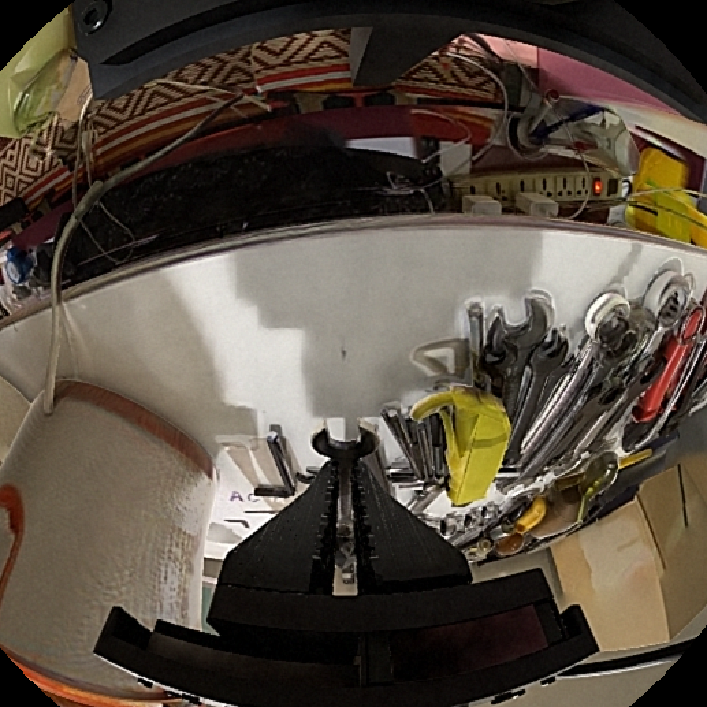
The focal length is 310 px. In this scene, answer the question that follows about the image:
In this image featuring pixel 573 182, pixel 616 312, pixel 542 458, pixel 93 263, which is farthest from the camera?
pixel 93 263

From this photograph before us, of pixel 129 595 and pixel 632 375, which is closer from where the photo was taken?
pixel 129 595

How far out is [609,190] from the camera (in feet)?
1.116

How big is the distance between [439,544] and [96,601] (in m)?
0.148

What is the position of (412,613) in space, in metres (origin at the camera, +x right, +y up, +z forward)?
(0.011, -0.047, 0.042)

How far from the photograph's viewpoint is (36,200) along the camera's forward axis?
0.919 feet

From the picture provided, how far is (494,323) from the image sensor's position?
0.384 ft

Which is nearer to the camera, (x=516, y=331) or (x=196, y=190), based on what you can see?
(x=516, y=331)

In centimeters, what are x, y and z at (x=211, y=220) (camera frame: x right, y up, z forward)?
(-18.7, 17.7, 35.4)

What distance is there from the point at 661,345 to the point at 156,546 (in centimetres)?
31.8

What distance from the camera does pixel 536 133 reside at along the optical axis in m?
0.295

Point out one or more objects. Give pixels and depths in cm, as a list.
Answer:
- power cord (96,192): 10.4 cm
- grey wrench (595,393): 13.5 cm

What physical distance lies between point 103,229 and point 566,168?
73.5cm

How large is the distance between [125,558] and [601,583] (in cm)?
54.9

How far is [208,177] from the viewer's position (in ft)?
1.125

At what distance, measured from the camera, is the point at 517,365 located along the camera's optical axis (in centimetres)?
13.4

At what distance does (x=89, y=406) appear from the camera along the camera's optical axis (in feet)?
0.419

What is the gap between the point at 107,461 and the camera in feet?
0.387
